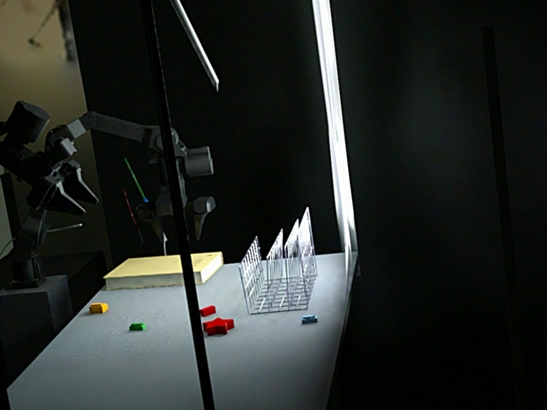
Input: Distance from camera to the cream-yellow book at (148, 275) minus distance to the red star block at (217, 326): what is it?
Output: 0.41 m
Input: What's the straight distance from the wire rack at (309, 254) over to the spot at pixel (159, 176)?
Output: 0.49 m
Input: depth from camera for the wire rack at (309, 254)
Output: 2.31 m
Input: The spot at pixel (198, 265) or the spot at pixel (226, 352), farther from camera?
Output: the spot at pixel (198, 265)
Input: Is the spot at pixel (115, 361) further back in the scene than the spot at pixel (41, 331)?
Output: no
